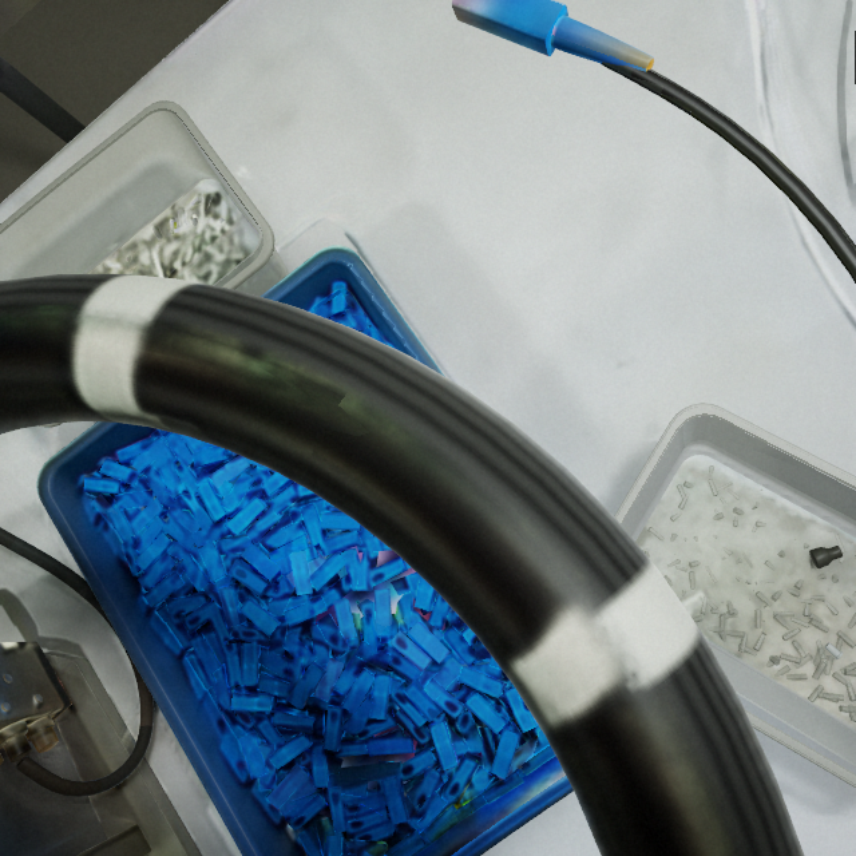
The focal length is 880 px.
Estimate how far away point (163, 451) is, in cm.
53.5
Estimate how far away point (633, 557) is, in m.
0.152
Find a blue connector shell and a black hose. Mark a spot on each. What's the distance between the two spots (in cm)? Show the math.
Blue connector shell: pixel (309, 681), depth ≈ 48.7 cm
Black hose: pixel (70, 788), depth ≈ 44.9 cm
Difference across the image ≈ 12.5 cm
Depth difference = 48.7 - 44.9 = 3.8 cm
Total distance = √(difference across the image² + depth difference²) = √(12.5² + 3.8²) = 13.1 cm
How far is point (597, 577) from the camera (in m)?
0.144
